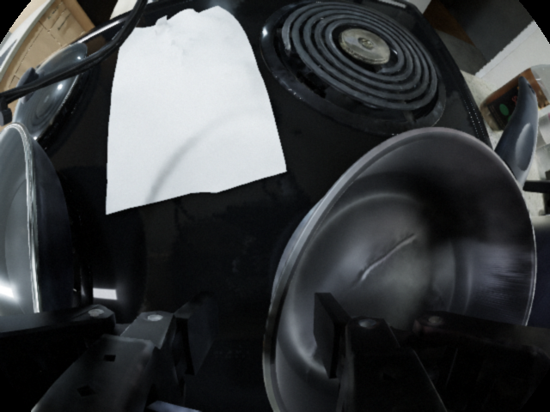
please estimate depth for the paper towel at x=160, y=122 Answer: 17.2 centimetres.
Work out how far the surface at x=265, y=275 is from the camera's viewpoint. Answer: 15.9 centimetres.
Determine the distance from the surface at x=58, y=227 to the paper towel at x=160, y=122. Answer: 12.8 centimetres.
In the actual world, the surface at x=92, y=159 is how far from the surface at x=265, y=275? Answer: 20.9 centimetres.
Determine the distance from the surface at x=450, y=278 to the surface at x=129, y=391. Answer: 22.2 centimetres.
